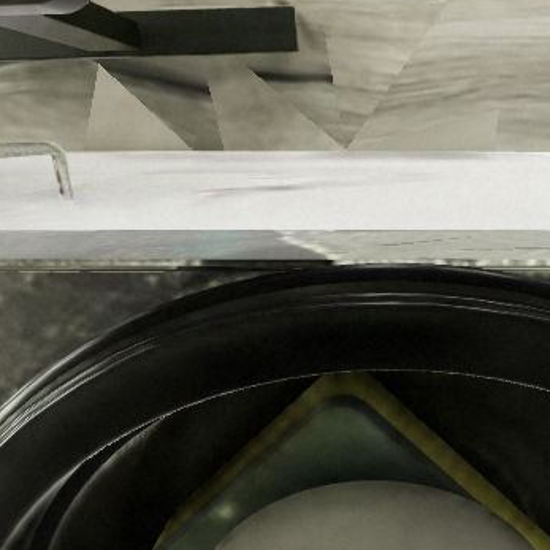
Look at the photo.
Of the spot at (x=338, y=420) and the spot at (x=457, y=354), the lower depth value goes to the spot at (x=457, y=354).
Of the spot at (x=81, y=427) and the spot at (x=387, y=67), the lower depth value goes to the spot at (x=81, y=427).
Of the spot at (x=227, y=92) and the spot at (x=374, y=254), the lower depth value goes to the spot at (x=374, y=254).
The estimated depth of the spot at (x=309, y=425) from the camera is 0.094 m.
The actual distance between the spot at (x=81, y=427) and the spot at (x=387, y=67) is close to 0.920 m.
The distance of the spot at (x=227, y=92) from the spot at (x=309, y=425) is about 0.931 m.
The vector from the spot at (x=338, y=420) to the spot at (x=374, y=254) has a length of 0.042 m.
